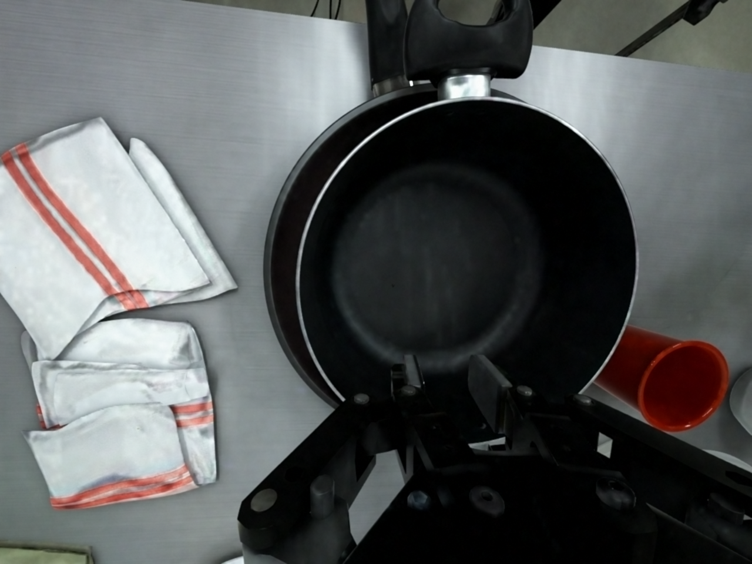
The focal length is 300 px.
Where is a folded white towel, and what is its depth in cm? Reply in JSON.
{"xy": [148, 395], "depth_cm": 27.5}
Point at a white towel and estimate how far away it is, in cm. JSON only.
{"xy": [93, 215], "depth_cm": 25.9}
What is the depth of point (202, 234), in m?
0.279
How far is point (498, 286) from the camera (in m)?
0.316
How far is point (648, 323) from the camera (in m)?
0.351
